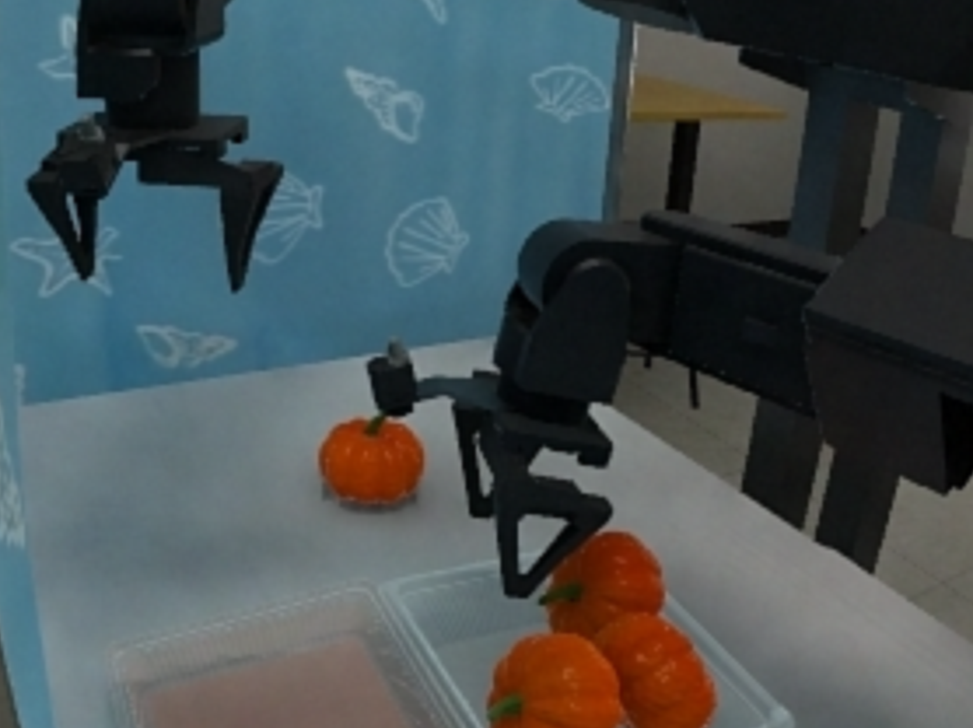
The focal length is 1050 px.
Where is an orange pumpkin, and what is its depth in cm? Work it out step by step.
Position in the image: (565, 684)
Edge pixels: (487, 710), (622, 710)
Size in the image = 622 - 487 = 135 px
True size ≈ 7.4 cm
Depth = focal length × true size / size in the image = 1050 × 7.4 / 135 = 57.6 cm
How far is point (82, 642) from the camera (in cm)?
66.5
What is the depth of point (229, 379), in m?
1.075
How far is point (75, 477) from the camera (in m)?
0.865
